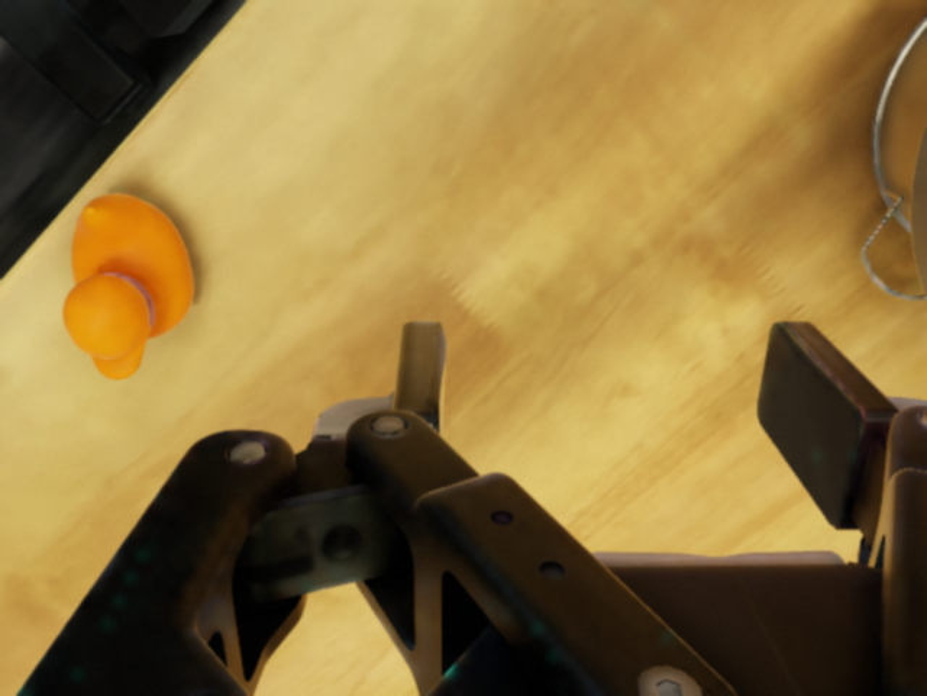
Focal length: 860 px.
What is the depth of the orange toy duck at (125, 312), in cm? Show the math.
True span ~ 5.6 cm
Opposite edges: (116, 379), (142, 200)
Span in the image = sqrt((142 - 116)**2 + (379 - 200)**2) = 181 px
Distance = focal length * true span / span in the image = 860 * 5.6 / 181 = 26.6 cm
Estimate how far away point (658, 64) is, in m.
0.269
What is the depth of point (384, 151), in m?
0.277
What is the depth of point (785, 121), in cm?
27.7
